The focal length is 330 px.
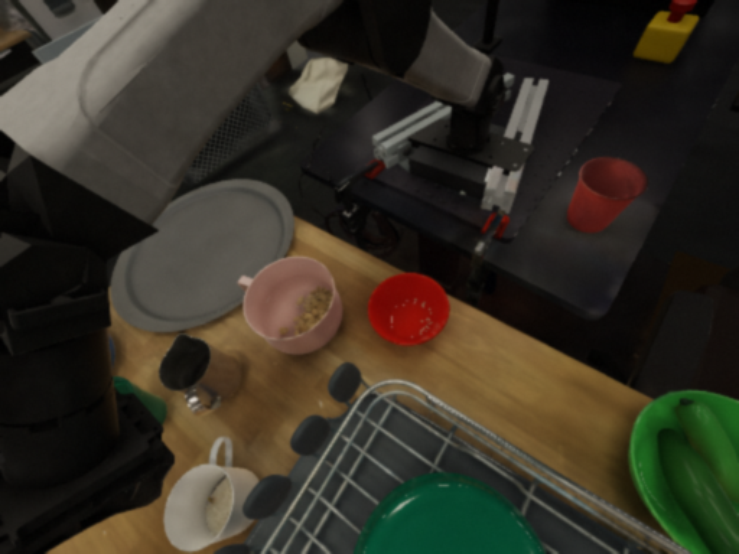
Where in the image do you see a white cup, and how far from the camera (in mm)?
[184,533], 344 mm

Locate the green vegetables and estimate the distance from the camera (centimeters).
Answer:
[715, 534], 28.8 centimeters

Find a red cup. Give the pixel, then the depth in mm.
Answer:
(596, 181), 481 mm

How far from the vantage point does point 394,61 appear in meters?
0.237

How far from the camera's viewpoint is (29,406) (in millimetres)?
168

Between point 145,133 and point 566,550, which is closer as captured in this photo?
point 145,133

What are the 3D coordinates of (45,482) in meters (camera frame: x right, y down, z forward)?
(-0.191, 0.121, 0.193)

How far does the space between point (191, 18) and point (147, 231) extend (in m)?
0.100

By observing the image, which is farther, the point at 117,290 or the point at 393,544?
the point at 117,290

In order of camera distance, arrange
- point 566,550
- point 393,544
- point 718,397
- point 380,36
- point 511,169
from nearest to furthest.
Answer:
point 380,36
point 393,544
point 566,550
point 718,397
point 511,169

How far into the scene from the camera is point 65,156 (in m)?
0.128

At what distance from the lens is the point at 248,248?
1.995 feet

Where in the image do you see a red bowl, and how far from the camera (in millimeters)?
(412, 295), 498 millimeters

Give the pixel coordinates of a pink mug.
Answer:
(290,280)

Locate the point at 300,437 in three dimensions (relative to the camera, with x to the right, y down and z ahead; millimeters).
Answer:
(-63, 149, 304)

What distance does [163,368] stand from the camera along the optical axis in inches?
16.72

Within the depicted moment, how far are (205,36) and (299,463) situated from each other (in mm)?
415

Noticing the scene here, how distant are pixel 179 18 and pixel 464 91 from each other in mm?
335

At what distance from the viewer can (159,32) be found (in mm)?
141

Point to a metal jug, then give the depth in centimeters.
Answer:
(210, 378), 41.6 centimeters

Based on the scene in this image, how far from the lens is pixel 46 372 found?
0.165 m

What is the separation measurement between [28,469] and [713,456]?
1.852ft

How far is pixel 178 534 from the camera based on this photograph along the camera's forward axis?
0.336 meters
